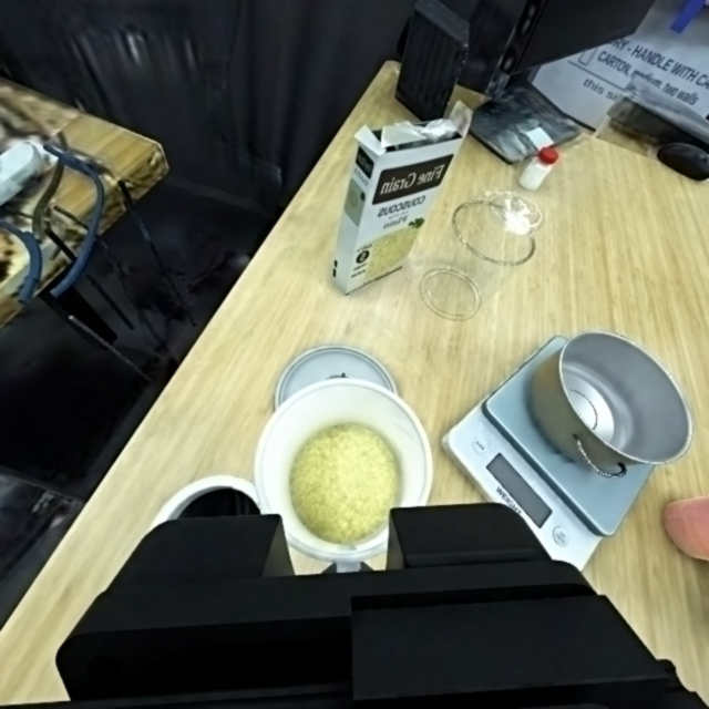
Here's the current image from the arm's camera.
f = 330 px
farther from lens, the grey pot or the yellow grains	the grey pot
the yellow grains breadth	0.060 m
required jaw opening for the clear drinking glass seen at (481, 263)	0.081 m
